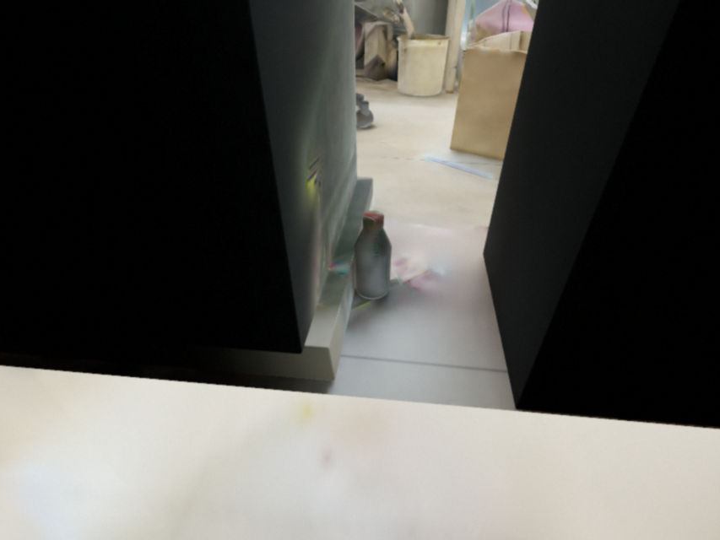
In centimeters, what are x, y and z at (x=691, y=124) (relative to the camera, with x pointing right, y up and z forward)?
(20.4, 8.9, 22.6)

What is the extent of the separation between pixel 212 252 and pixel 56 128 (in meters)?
0.135

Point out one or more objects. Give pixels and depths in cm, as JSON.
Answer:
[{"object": "grey bottle", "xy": [366, 253], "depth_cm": 51.6}, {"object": "cream container", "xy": [414, 79], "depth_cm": 148.8}]

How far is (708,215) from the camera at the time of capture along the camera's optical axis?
0.258 m

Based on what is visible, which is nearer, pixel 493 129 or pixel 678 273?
pixel 678 273

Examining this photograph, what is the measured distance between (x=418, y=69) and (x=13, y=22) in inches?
55.99

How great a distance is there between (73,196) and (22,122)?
0.058 metres

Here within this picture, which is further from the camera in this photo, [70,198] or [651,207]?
[70,198]

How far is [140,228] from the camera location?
339 millimetres

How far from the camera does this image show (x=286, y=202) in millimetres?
325

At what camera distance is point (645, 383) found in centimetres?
36.6

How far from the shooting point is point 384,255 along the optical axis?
0.520m

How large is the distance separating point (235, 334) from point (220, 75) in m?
0.247

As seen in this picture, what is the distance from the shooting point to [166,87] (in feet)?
0.866

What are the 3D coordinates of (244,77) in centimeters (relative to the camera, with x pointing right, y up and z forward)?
(-7.3, 12.3, 25.3)

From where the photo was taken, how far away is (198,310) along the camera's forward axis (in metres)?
0.392

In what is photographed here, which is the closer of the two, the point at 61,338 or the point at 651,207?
the point at 651,207

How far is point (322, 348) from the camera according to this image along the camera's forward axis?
41.8 centimetres
